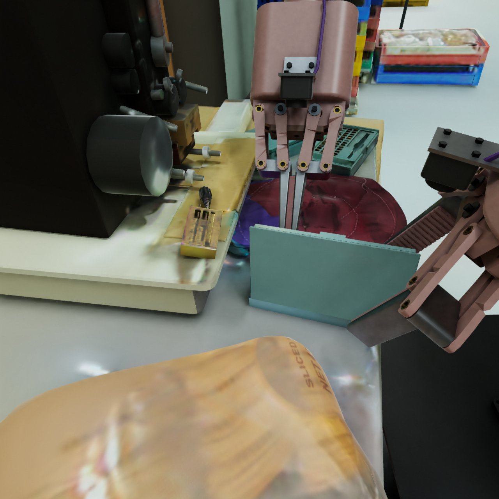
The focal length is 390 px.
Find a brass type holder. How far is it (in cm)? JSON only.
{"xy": [207, 239], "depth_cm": 29.5}
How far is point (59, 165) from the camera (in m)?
0.283
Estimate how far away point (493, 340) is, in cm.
79.5
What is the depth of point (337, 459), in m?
0.161
